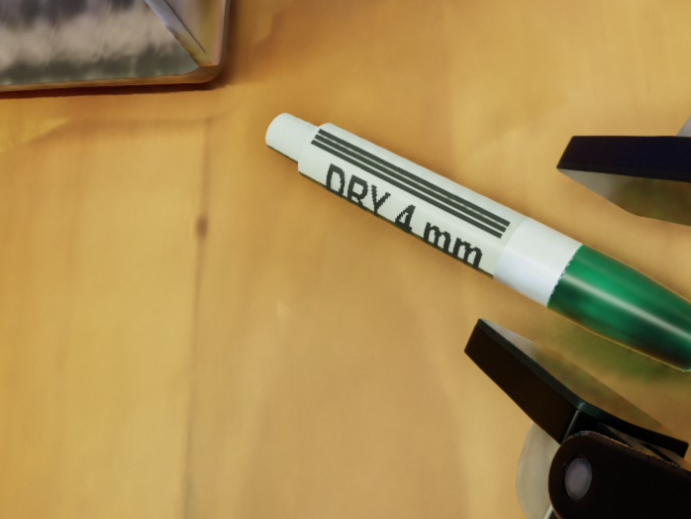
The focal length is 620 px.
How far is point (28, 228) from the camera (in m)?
0.197
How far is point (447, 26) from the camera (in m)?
0.181
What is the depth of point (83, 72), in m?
0.191
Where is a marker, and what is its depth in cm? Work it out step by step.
Position in the image: (385, 184)
Edges: (402, 231), (433, 171)
Apparent span = √((433 − 402)² + (231 − 171)²) = 68 px
Real span ≈ 1.7 cm
Depth = focal length × real span ÷ apparent span = 620 × 1.7 ÷ 68 = 15.5 cm
